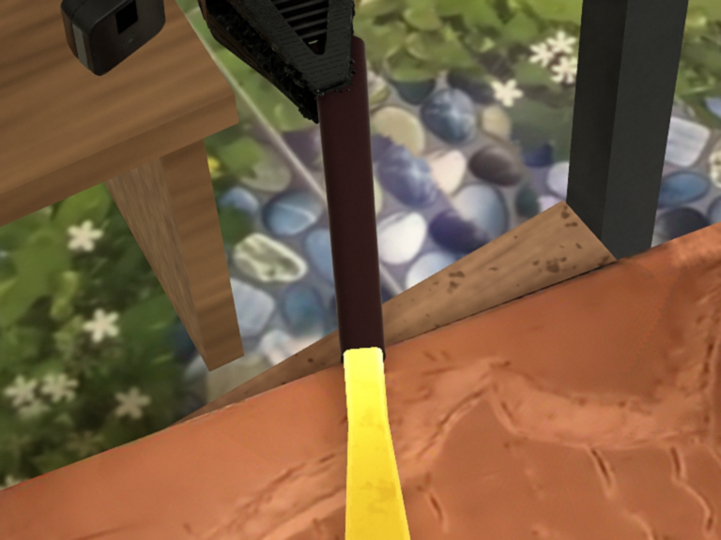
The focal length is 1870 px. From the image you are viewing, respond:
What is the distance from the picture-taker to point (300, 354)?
2.421 feet

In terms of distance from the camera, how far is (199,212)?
1074mm

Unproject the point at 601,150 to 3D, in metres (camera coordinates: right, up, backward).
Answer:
(0.146, 0.073, -1.134)

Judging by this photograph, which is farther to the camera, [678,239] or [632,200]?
[632,200]

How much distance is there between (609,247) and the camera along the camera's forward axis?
3.977ft

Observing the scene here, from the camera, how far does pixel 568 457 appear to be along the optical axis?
685mm

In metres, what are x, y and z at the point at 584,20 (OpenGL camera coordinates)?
(0.129, 0.144, -1.074)

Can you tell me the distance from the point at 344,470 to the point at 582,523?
89mm

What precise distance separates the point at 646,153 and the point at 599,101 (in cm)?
5.9

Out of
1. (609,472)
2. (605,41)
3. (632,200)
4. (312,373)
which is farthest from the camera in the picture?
(632,200)

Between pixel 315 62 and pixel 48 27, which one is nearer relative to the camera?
pixel 315 62

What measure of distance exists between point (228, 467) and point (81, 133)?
32.5 cm

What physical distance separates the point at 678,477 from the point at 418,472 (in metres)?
0.095

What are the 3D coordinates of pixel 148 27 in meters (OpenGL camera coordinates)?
(-0.093, 0.107, -0.823)

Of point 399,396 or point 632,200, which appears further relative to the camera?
point 632,200

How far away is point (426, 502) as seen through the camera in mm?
677

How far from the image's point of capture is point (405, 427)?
69.7cm

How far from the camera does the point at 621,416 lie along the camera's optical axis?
27.35 inches

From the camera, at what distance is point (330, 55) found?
2.546ft

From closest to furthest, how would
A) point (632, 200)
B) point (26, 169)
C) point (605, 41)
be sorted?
point (26, 169)
point (605, 41)
point (632, 200)

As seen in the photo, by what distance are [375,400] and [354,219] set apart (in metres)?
0.084

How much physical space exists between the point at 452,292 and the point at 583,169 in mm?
441

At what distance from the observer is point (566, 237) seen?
2.504ft
